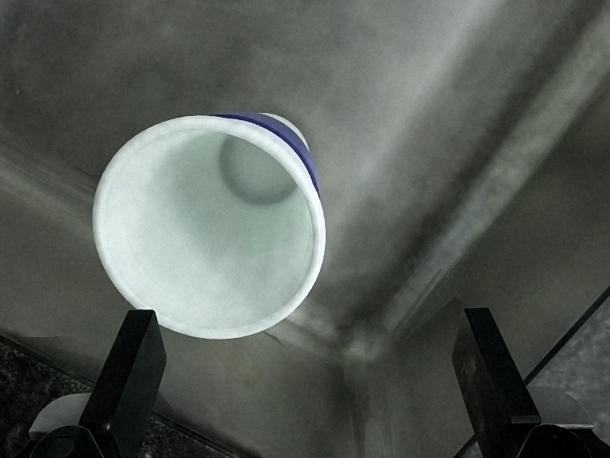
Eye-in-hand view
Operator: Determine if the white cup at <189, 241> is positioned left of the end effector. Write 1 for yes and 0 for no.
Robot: 1
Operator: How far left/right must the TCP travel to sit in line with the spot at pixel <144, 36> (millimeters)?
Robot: Left 109 mm
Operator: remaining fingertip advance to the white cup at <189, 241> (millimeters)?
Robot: 95 mm
